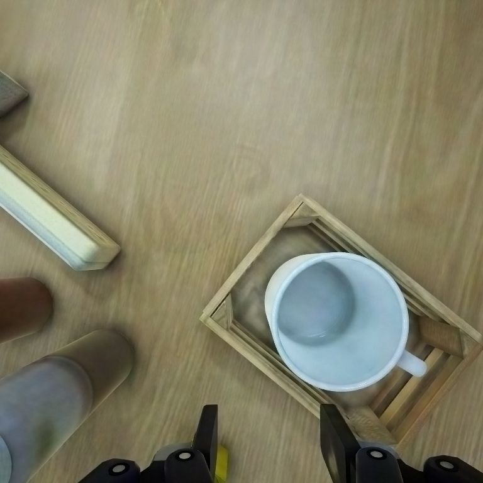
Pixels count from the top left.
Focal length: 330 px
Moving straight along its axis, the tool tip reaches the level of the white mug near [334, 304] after 12.0 cm.
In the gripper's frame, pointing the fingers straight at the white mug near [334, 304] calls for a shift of 6.3 cm to the right and 4.0 cm up.
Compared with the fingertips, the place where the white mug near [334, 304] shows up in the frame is higher.
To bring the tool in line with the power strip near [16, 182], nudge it left.
